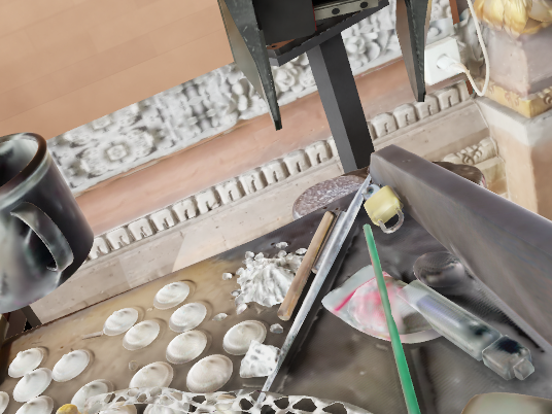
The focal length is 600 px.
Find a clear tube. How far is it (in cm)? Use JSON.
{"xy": [487, 345], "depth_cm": 28.8}
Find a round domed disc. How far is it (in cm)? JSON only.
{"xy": [214, 373], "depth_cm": 34.5}
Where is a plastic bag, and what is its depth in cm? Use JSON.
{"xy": [346, 303], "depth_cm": 36.2}
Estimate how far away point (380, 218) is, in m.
0.409
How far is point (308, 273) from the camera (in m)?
0.394
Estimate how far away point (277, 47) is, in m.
0.829
